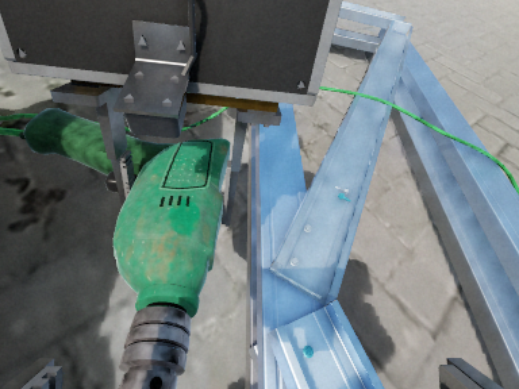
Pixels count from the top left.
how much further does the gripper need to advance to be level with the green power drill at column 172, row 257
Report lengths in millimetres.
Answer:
81 mm
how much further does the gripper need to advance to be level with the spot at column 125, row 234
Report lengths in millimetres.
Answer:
87 mm
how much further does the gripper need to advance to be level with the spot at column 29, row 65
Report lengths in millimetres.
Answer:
60 mm
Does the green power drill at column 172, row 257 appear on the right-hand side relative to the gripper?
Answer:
No
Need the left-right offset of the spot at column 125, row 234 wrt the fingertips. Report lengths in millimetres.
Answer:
Left: 70 mm
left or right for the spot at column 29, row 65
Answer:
Left
